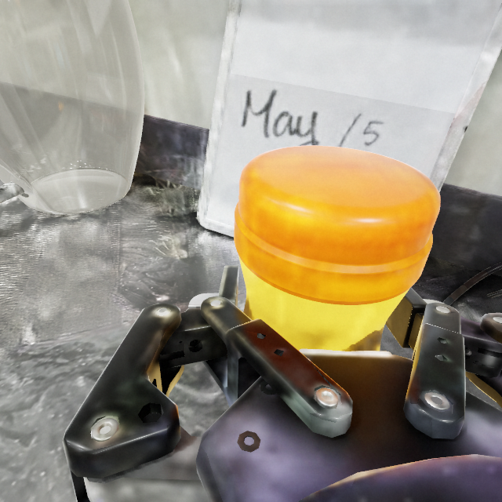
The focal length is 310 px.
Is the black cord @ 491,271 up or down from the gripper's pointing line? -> down
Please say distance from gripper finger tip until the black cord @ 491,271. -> around 353 mm
